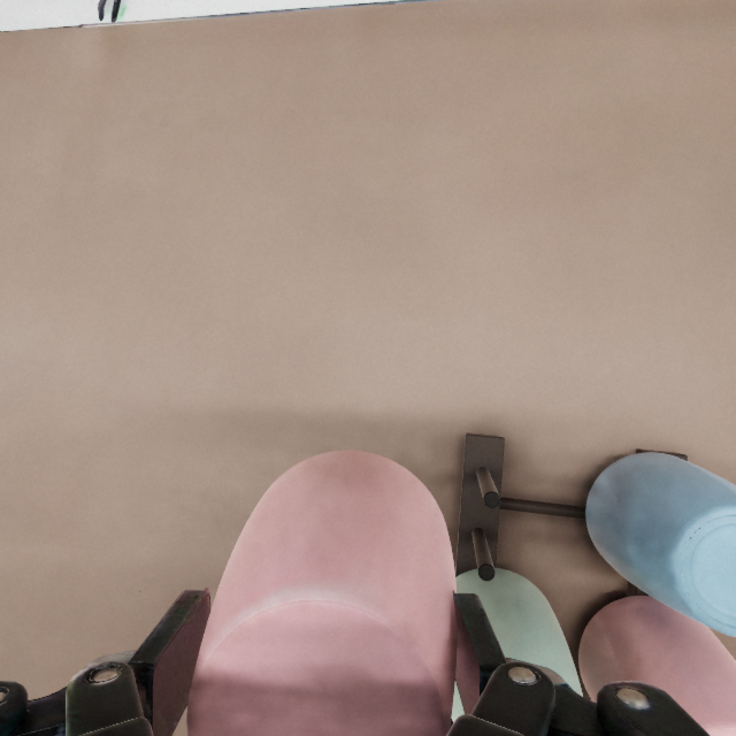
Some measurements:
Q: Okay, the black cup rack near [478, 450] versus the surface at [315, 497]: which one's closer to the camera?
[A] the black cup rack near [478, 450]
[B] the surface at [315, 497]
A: [B]
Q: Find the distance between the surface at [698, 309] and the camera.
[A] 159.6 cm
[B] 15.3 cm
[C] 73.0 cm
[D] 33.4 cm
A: [D]
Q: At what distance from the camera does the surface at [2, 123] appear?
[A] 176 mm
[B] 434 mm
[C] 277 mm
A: [B]
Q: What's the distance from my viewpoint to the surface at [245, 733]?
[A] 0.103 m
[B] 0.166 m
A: [A]
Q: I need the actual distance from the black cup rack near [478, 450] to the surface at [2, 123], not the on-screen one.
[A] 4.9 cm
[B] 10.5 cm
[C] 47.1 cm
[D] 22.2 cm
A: [C]
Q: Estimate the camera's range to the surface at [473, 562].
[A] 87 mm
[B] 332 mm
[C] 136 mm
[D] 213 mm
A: [B]
